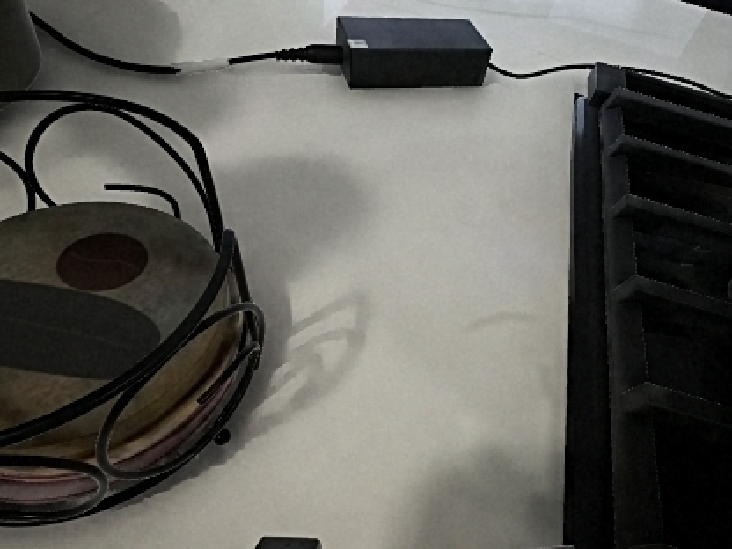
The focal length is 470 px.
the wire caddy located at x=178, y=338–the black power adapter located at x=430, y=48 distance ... 0.289 meters
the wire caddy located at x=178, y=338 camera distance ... 0.116 meters
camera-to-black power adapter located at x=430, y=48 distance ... 0.326 meters
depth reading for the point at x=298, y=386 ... 0.197 meters
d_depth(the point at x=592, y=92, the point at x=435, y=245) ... 0.089 meters
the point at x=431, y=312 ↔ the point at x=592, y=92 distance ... 0.244 meters
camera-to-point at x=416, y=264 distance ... 0.242 meters
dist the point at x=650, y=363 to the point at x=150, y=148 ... 0.302 meters
